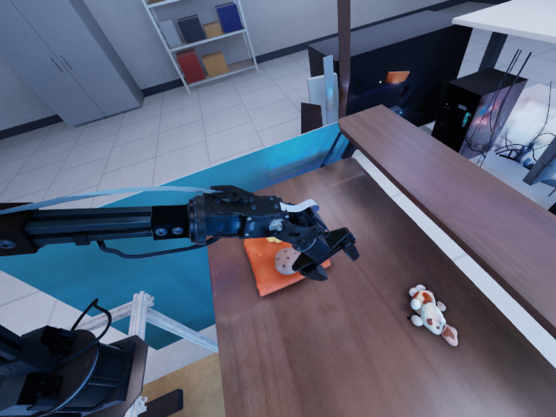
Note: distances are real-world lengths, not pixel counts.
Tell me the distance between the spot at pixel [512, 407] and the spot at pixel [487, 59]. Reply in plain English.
Estimated: 2.007 m.
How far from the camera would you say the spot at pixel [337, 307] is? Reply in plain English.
Estimated at 0.402 m.
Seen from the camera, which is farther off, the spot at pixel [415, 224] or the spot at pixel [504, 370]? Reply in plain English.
It would be the spot at pixel [415, 224].
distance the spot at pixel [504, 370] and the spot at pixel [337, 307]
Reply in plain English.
About 0.243 m apart.
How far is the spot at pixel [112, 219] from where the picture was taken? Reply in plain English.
It's roughly 0.208 m from the lens.
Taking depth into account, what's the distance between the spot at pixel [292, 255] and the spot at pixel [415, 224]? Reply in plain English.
roughly 0.274 m
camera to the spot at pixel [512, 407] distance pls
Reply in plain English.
The camera is 0.266 m from the spot at pixel [512, 407].
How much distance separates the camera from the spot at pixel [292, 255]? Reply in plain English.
0.440 m, roughly.
